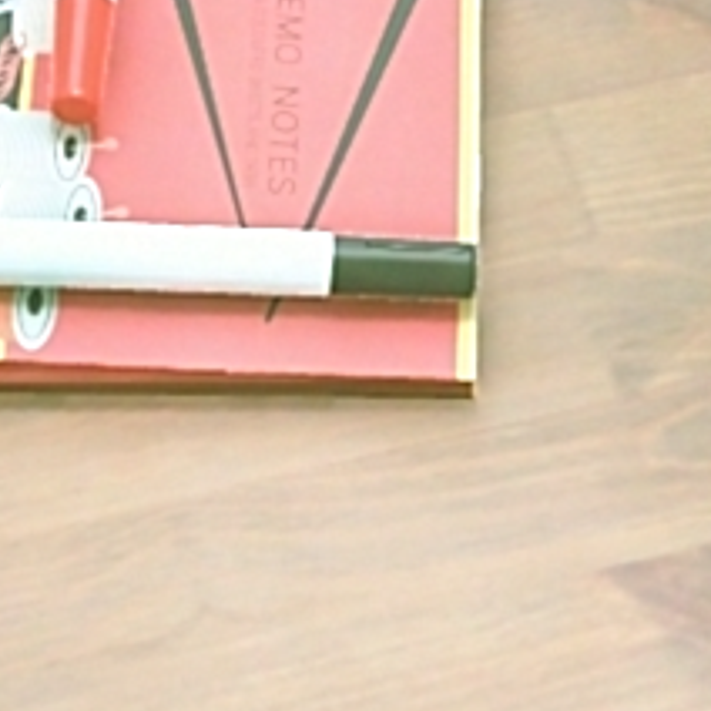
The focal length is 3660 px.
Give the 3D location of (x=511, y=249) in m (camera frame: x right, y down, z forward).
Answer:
(0.038, -0.026, 0.892)

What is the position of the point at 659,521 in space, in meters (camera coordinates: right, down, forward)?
(0.070, 0.038, 0.844)

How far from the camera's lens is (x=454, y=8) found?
3.036 feet

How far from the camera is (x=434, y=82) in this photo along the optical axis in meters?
0.911

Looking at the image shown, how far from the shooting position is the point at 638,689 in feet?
2.684

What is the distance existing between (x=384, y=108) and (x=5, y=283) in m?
0.109

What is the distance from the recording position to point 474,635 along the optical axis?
82.7cm

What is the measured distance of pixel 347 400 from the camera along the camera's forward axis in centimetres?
86.6

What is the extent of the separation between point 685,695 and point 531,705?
1.37 inches

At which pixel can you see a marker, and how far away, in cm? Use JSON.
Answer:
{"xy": [303, 256], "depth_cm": 85.9}

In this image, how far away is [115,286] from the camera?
0.863 metres

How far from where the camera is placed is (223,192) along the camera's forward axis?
2.919 ft

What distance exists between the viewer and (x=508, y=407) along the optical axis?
0.864m
